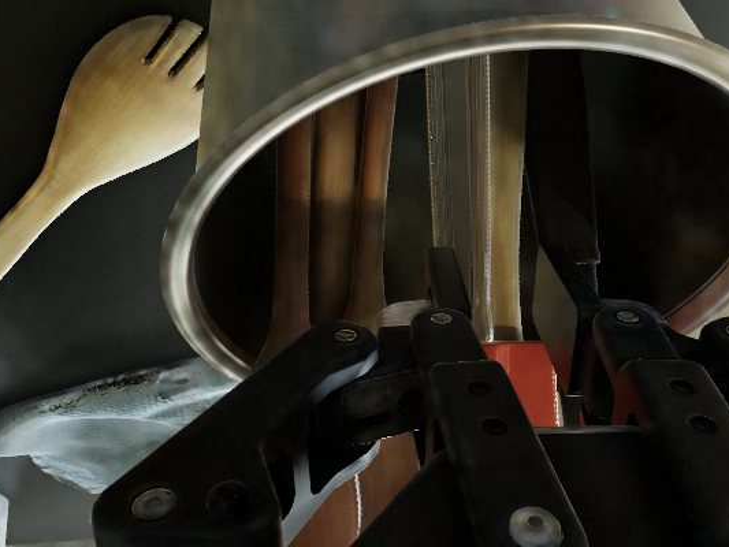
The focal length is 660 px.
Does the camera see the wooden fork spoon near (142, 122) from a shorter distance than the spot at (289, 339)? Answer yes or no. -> No.
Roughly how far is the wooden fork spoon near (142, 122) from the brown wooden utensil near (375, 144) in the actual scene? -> 14.9 cm.
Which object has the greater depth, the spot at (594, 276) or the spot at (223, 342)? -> The spot at (594, 276).
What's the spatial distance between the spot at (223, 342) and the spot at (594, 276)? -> 10.8 cm.
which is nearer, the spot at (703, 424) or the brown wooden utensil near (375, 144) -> The spot at (703, 424).
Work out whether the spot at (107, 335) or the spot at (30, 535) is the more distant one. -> The spot at (30, 535).
